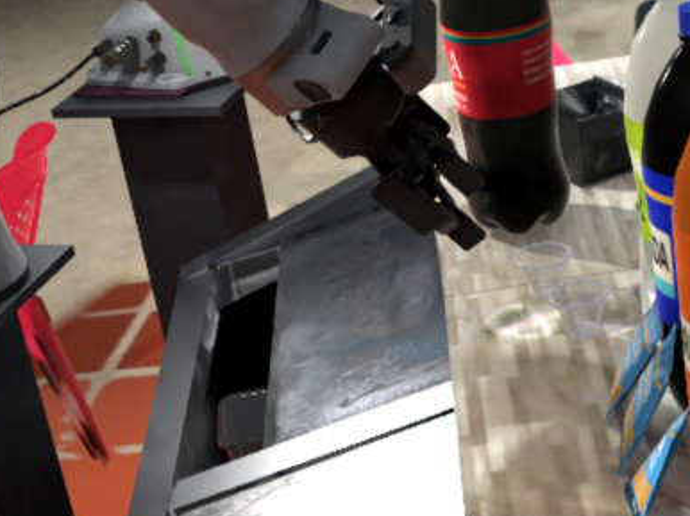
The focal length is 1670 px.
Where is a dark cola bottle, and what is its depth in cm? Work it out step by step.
Position in the image: (488, 91)
Opposite edges: (452, 82), (554, 70)
Size in pixels = √((554 − 452)² + (82 − 70)²) = 103 px
Actual size ≈ 9.8 cm
Distance from the camera = focal length × actual size ÷ size in pixels = 1670 × 9.8 ÷ 103 = 158.9 cm
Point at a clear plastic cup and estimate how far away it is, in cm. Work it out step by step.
Position in the image: (592, 295)
Opposite edges: (563, 318), (609, 290)
Size in pixels = √((609 − 563)² + (318 − 290)²) = 54 px
Actual size ≈ 4.6 cm
Distance from the camera = focal length × actual size ÷ size in pixels = 1670 × 4.6 ÷ 54 = 142.3 cm
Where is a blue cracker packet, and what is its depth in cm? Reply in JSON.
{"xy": [635, 359], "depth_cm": 129.7}
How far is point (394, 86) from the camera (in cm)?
127.5
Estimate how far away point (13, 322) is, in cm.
173.8
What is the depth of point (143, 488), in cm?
166.6
